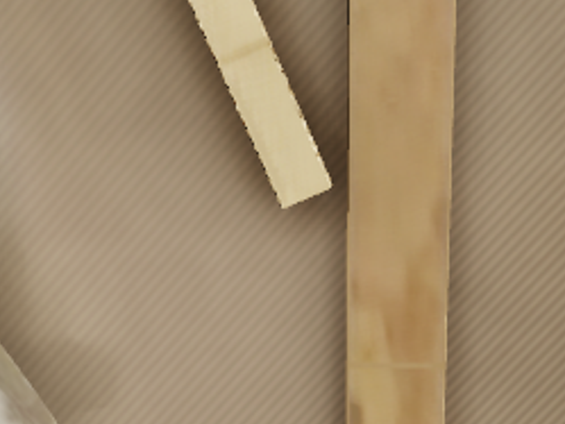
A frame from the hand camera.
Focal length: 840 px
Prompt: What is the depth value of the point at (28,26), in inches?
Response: 6.2 in

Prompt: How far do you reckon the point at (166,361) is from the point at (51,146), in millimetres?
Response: 46 mm

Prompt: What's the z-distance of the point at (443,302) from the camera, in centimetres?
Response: 15.6 cm

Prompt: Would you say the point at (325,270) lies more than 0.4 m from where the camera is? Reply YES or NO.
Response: NO

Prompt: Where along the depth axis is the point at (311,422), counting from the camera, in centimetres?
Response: 16.5 cm

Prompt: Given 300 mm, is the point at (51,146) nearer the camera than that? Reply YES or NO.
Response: YES

